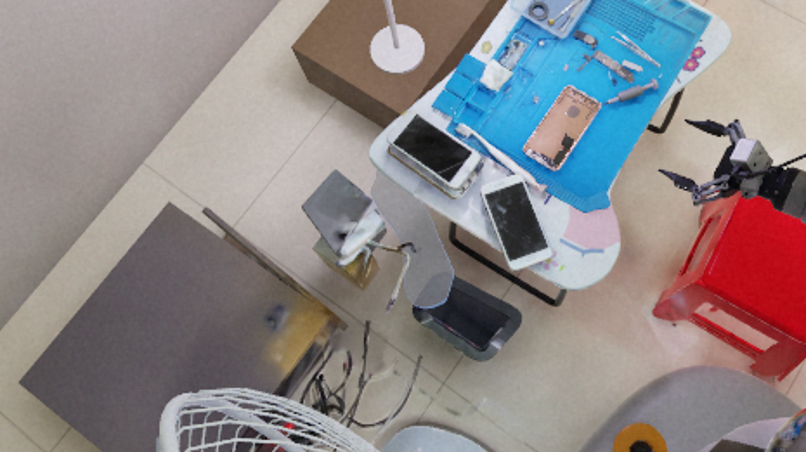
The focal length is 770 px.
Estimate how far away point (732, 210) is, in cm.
151.1
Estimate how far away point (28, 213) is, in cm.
161.1
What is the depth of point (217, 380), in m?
1.505
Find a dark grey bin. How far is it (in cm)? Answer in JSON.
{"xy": [465, 312], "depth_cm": 167.7}
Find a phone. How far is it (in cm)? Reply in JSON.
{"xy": [520, 234], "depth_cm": 128.6}
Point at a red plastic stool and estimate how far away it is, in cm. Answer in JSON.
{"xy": [794, 267], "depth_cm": 145.7}
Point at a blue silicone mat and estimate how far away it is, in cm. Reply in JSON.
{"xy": [619, 7], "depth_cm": 145.7}
